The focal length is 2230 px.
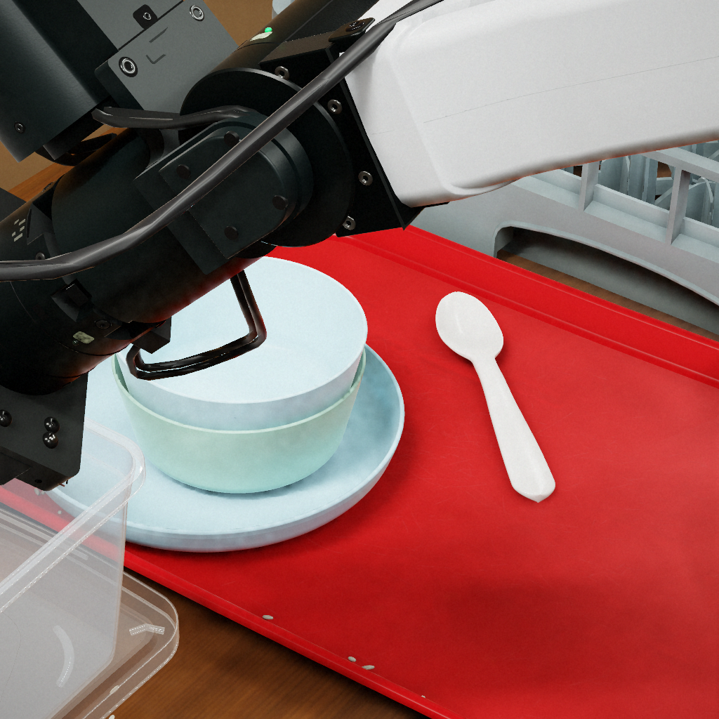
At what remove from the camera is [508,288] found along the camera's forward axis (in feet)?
3.851

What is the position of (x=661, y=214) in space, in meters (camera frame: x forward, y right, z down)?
(1.136, 0.154, -0.074)

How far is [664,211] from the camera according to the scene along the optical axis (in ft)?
3.720

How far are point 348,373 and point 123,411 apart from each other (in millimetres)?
134

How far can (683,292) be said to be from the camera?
1159 mm

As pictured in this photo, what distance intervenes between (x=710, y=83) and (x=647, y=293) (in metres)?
0.617

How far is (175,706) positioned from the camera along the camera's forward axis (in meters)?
0.935

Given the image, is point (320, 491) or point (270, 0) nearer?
point (320, 491)

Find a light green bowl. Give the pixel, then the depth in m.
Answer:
(319, 436), 1.019 m

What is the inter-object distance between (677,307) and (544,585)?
0.762ft

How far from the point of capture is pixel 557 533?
1021 mm

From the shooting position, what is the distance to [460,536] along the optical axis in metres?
1.018

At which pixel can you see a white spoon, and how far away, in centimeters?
(524, 463), 105.2 centimeters

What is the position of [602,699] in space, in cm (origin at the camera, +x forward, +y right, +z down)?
(93.3, 10.2, 14.3)

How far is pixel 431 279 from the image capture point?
1.190 metres

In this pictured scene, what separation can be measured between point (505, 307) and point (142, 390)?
0.245 m

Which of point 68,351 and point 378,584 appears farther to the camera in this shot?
point 378,584

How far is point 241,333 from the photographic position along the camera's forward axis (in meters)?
1.094

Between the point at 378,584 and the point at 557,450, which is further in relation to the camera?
the point at 557,450
